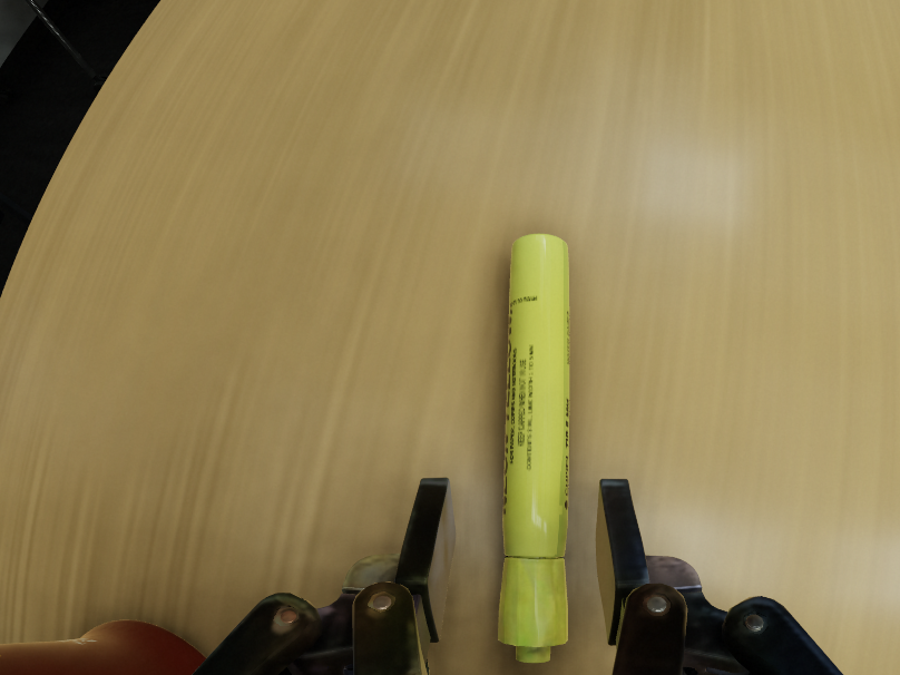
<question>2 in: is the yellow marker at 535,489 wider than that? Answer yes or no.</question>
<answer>No.</answer>
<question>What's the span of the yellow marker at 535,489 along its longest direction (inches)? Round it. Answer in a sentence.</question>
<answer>I make the yellow marker at 535,489 about 4 in.</answer>
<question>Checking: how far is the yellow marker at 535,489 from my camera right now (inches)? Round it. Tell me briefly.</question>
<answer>Depth: 6 in.</answer>
